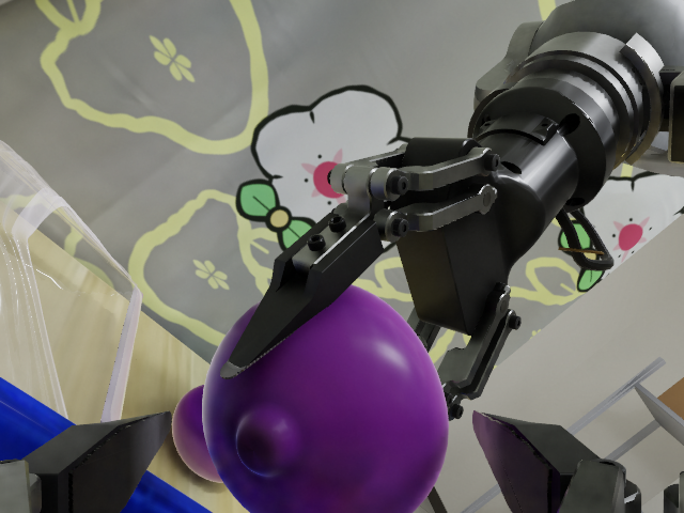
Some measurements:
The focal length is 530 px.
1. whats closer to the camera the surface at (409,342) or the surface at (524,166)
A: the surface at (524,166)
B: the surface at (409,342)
B
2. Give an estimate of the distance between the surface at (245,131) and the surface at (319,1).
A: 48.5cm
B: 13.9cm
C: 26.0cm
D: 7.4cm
B
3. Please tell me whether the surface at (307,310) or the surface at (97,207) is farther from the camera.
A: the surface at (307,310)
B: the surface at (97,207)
B
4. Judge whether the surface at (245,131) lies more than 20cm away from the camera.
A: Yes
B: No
A
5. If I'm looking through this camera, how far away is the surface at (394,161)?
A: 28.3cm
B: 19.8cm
B
